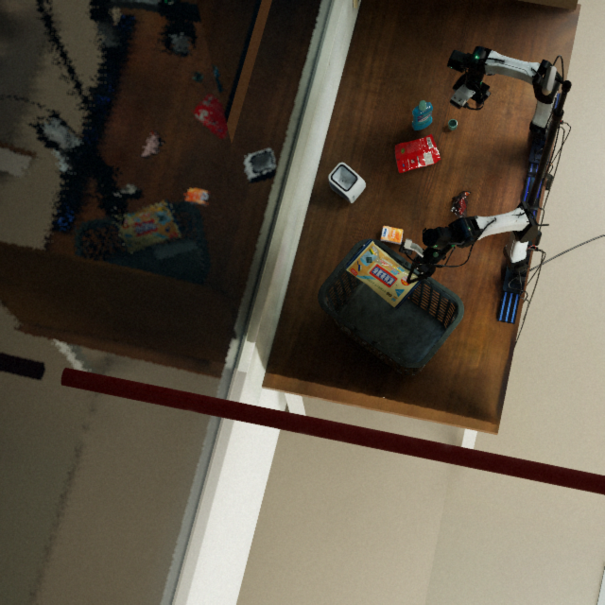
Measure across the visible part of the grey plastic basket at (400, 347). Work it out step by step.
Actual size ≈ 43.5 cm
Edges: (336, 266), (442, 344)
Apparent size = √((442 − 336)² + (344 − 266)²) = 132 px
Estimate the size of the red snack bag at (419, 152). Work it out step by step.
Actual size ≈ 15.4 cm
Edges: (396, 159), (437, 147)
Apparent size = √((437 − 396)² + (159 − 147)²) = 43 px
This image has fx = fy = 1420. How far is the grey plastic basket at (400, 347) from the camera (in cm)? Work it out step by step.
Depth = focal length × actual size ÷ apparent size = 1420 × 43.5 ÷ 132 = 468.0 cm
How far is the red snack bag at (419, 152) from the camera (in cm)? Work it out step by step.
Depth = focal length × actual size ÷ apparent size = 1420 × 15.4 ÷ 43 = 508.6 cm
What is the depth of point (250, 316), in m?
4.528
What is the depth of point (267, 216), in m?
4.486
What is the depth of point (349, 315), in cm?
488.4
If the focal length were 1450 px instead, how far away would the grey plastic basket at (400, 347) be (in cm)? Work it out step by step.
Depth = focal length × actual size ÷ apparent size = 1450 × 43.5 ÷ 132 = 477.8 cm
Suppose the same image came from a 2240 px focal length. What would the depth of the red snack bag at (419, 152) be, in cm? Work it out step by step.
Depth = focal length × actual size ÷ apparent size = 2240 × 15.4 ÷ 43 = 802.2 cm
